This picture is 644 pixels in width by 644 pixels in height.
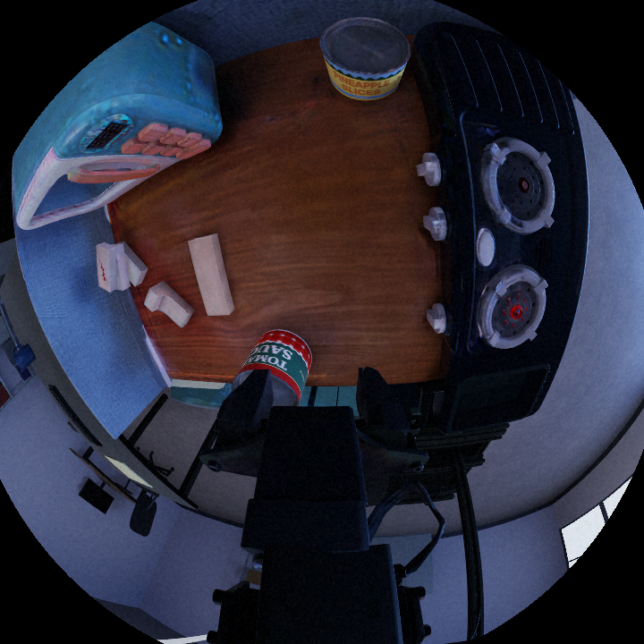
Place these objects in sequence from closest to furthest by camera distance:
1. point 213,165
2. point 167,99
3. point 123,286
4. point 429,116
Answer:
point 167,99
point 429,116
point 213,165
point 123,286

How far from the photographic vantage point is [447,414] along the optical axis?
25.1cm

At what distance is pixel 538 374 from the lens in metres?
0.22

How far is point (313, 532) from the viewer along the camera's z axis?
1.50 inches

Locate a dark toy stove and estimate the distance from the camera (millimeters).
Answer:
(503, 295), 176 millimeters

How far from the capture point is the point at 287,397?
23.0 centimetres

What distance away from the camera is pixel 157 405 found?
1.40 meters

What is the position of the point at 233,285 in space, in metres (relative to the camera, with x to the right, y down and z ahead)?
(-0.098, -0.041, 0.253)

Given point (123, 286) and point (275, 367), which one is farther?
point (123, 286)

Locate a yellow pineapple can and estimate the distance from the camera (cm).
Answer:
[366, 70], 10.3 cm

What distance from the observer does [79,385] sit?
0.27m

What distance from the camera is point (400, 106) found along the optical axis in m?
0.15

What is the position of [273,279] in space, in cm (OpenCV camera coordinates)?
(-5.0, -4.4, 24.4)

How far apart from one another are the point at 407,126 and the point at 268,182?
0.457 ft

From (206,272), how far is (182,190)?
0.10m

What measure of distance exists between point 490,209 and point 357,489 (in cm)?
20.7

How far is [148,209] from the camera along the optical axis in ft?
0.71

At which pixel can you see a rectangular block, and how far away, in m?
(109,256), 0.204 m

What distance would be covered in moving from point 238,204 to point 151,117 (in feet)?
0.42

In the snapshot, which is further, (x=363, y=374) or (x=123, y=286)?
(x=123, y=286)
